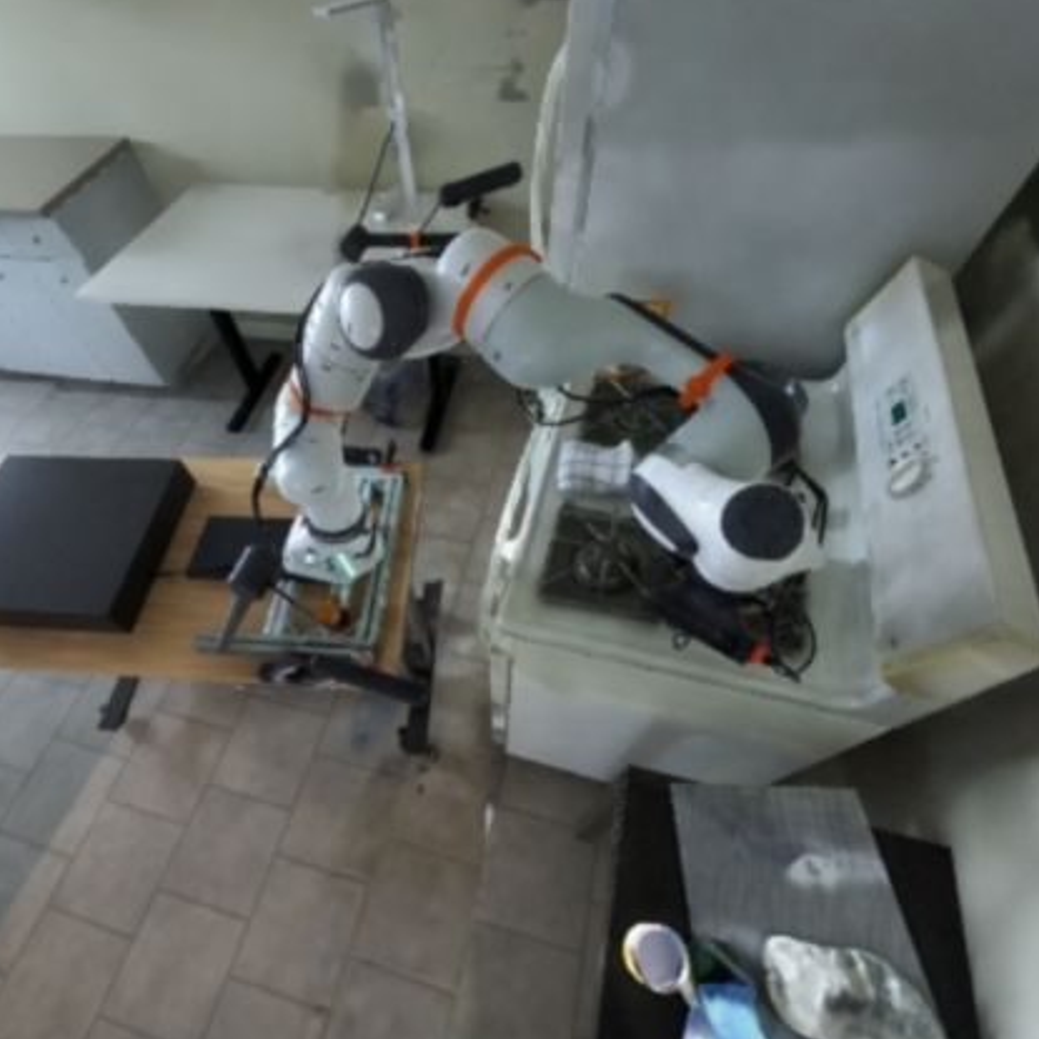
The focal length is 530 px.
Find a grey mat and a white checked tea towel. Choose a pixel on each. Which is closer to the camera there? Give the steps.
Grey mat: at (739, 832), depth ≈ 87.9 cm
White checked tea towel: at (609, 464), depth ≈ 104.0 cm
Comparison: 87.9 < 104.0
Answer: grey mat
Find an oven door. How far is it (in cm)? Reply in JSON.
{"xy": [484, 624], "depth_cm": 107.3}
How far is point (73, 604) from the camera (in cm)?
111.8
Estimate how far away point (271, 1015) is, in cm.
140.2
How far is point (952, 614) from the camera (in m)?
0.64
